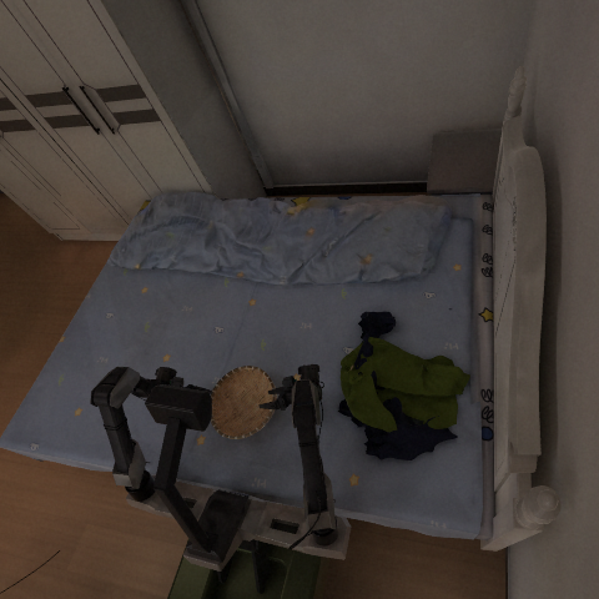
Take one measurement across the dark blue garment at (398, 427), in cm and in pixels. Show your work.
Actual size ≈ 19.6 cm
Edges: (398, 399), (398, 458)
Size in pixels = 458 − 399 = 59 px
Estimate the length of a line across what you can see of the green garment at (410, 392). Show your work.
Actual size ≈ 44.0 cm
Edges: (340, 373), (457, 405)
Size in pixels = √((457 − 340)² + (405 − 373)²) = 121 px
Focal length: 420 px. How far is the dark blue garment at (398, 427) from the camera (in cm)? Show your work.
Depth = focal length × actual size ÷ size in pixels = 420 × 19.6 ÷ 59 = 139.5 cm
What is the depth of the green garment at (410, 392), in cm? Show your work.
Depth = focal length × actual size ÷ size in pixels = 420 × 44.0 ÷ 121 = 152.7 cm
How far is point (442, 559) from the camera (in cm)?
161.1
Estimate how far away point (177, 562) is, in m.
1.795
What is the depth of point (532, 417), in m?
0.950
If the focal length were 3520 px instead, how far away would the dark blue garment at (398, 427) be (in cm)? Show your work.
Depth = focal length × actual size ÷ size in pixels = 3520 × 19.6 ÷ 59 = 1169.4 cm
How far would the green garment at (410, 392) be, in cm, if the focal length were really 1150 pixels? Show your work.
Depth = focal length × actual size ÷ size in pixels = 1150 × 44.0 ÷ 121 = 418.2 cm
